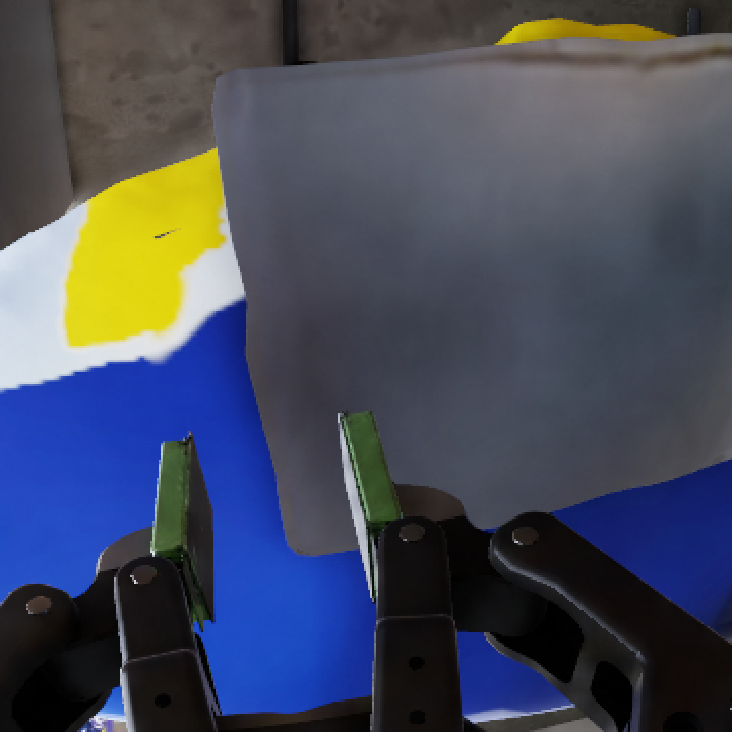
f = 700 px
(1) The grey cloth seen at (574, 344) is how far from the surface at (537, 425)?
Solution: 2.8 centimeters
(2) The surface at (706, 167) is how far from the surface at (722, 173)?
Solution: 0.7 centimeters
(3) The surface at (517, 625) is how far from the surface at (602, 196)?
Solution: 11.1 centimeters
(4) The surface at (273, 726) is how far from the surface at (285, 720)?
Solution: 0.2 centimeters
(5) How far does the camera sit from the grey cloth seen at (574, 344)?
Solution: 19.7 centimeters
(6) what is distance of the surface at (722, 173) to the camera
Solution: 17.9 centimeters
